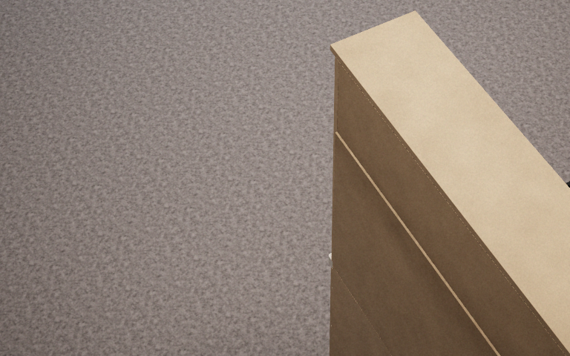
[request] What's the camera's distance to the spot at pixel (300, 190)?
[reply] Relative to the camera, the spot at pixel (300, 190) sits at a depth of 2.41m.
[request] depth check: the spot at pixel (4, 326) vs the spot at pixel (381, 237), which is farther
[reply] Of the spot at pixel (4, 326) and the spot at pixel (381, 237), the one with the larger depth is the spot at pixel (4, 326).
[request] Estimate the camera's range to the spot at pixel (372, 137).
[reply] From the lens, the spot at pixel (372, 137) is about 1.19m away.
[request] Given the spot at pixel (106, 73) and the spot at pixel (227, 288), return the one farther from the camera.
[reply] Comparing the spot at pixel (106, 73) with the spot at pixel (227, 288), the object at greater depth is the spot at pixel (106, 73).
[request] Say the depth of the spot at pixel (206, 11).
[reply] The range from the camera to the spot at pixel (206, 11) is 2.77m.
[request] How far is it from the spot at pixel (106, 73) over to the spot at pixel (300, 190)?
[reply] A string stretched from the spot at pixel (106, 73) to the spot at pixel (300, 190) would measure 0.61m.
